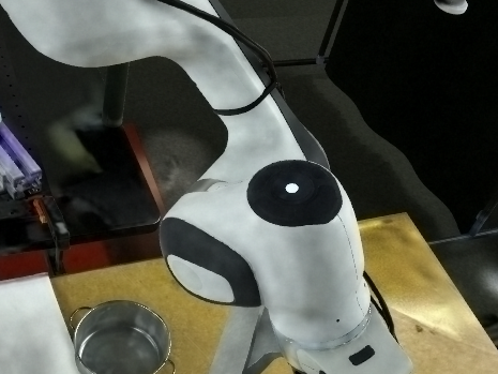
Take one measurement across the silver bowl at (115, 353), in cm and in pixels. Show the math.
Actual size: about 12.0 cm
Edges: (75, 356), (170, 340)
Size in the image = sqrt((170 - 75)^2 + (356 - 340)^2) = 96 px
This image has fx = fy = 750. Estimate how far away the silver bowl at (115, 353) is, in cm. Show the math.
Distance = focal length * actual size / size in the image = 750 * 12.0 / 96 = 93.8 cm
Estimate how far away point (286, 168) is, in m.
0.568
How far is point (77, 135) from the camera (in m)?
1.215
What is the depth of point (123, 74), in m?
1.166
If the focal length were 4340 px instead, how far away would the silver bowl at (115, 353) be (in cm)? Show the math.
Distance = focal length * actual size / size in the image = 4340 * 12.0 / 96 = 542.5 cm
